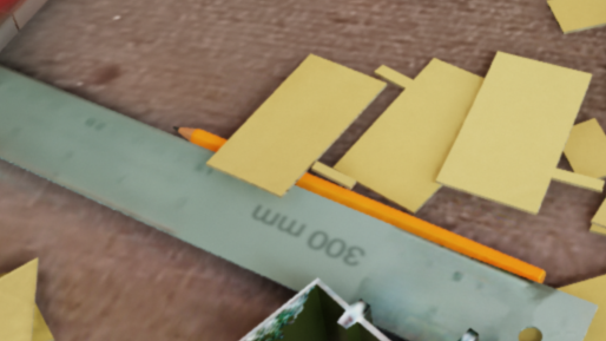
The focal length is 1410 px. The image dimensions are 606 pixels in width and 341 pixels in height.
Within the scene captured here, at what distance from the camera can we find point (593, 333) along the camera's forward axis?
452 mm

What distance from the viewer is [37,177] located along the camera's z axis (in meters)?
0.525

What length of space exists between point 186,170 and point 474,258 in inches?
4.37

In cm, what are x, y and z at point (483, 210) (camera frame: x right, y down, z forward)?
(6.3, 1.4, 49.2)

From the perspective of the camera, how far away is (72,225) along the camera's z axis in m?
0.509

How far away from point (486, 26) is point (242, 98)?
0.099 metres

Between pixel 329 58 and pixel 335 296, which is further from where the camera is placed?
pixel 329 58

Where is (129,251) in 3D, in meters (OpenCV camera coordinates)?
(-0.061, 0.029, 0.499)

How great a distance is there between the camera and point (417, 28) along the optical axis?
54.9 cm

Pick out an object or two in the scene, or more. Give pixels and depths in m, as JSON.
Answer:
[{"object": "orange pencil", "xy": [425, 229], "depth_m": 0.482}]

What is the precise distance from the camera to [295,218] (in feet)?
1.612

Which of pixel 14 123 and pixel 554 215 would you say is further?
pixel 14 123

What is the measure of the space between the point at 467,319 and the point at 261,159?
0.324 ft

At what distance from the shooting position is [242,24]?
0.561m

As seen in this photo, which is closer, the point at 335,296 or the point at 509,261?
the point at 335,296

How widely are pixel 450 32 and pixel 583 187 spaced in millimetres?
92

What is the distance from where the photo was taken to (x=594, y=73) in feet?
1.721

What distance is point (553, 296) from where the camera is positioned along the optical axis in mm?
458
